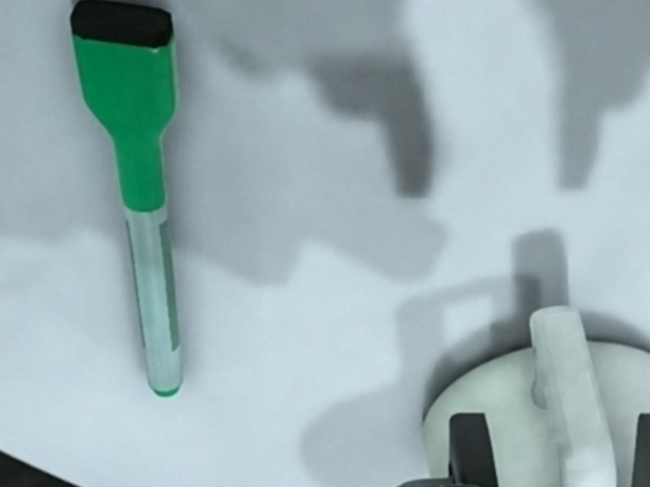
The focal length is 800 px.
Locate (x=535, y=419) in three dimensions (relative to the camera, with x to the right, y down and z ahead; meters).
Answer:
(0.062, 0.052, 0.226)

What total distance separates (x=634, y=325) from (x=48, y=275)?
16.9cm

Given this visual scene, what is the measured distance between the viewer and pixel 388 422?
27.4cm

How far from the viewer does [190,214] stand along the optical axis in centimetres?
21.4

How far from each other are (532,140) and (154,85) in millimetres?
86

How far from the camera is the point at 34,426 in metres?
0.279

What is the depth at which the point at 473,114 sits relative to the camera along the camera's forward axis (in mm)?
190

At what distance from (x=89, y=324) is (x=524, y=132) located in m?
0.135

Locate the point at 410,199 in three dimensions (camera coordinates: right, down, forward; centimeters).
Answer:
(2.3, -1.1, 20.8)

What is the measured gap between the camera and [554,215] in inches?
8.22

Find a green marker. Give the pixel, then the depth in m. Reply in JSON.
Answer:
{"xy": [154, 311], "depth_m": 0.224}

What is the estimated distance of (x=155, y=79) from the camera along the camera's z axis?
0.579ft

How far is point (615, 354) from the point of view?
236 mm

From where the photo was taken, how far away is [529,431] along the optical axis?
22.4cm
